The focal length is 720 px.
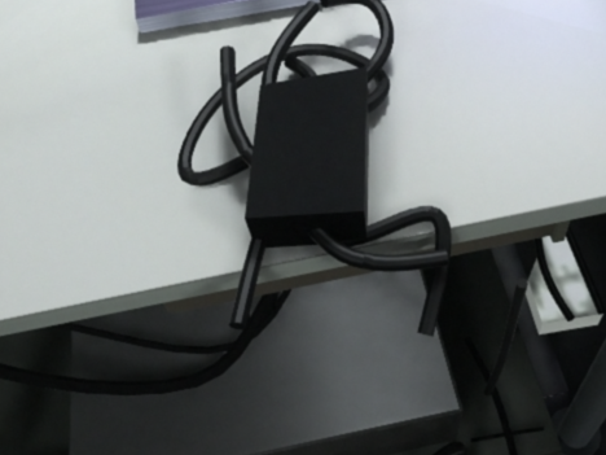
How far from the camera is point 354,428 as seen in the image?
26.50 inches

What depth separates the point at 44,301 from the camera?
0.353m

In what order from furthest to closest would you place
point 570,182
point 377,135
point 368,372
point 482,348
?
1. point 482,348
2. point 368,372
3. point 377,135
4. point 570,182

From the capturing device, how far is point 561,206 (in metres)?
0.346

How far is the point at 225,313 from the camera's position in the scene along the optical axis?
0.756m

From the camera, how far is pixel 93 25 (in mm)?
458

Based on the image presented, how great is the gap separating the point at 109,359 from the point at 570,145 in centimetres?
53.3

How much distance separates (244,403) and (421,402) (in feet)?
0.557

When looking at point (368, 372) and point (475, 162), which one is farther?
point (368, 372)

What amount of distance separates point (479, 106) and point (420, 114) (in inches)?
1.30

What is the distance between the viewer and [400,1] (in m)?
0.438

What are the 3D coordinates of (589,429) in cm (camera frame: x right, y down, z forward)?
(34.8, 24.6, 84.9)

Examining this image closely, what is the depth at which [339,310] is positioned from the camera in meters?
0.741

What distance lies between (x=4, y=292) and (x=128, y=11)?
199 millimetres

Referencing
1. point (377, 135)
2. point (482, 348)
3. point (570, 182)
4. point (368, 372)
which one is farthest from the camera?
point (482, 348)

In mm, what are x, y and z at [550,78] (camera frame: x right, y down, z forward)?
(139, -83, 390)

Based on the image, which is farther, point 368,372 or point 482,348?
point 482,348

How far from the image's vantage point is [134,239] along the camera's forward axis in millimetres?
366

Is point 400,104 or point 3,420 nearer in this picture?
point 400,104

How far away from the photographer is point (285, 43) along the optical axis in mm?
389

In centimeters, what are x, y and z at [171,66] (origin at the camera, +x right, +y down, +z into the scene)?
(-7.7, -9.5, 43.0)

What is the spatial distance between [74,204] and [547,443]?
55.1cm

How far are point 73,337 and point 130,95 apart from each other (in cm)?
41.2
